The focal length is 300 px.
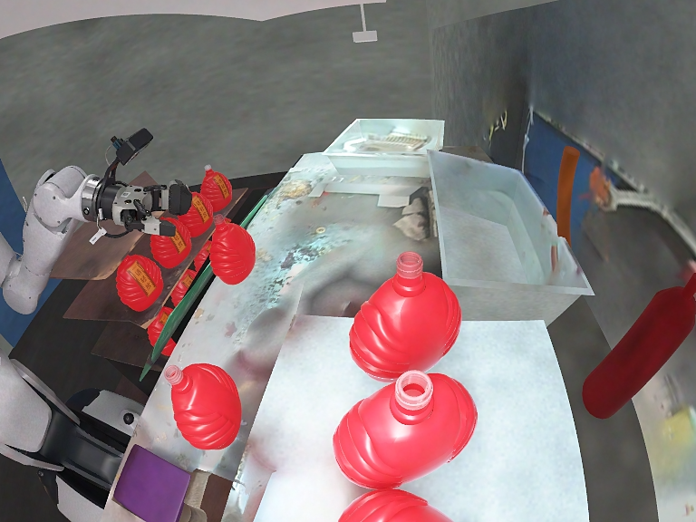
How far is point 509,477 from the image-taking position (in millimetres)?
223

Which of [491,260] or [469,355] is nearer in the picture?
[469,355]

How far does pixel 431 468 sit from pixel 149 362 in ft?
1.891

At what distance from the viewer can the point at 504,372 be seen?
0.320 metres

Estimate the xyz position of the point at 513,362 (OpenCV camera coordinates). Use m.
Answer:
(0.211, 0.130, 0.328)

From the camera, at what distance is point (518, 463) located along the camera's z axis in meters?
0.232

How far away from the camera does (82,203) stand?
336 mm

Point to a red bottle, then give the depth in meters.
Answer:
(611,381), 0.296 meters

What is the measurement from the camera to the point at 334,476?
25.7 cm

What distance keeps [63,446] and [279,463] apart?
1019 mm

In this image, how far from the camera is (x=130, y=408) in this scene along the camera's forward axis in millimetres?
810

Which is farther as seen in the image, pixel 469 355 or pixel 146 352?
pixel 146 352

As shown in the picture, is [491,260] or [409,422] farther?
[491,260]

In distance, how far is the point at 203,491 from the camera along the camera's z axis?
0.218 m

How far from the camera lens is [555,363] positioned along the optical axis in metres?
0.312

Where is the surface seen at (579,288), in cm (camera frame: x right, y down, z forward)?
(34.2, 4.1, 35.0)

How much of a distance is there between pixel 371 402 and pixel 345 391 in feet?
0.467

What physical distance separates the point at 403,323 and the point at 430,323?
0.028m
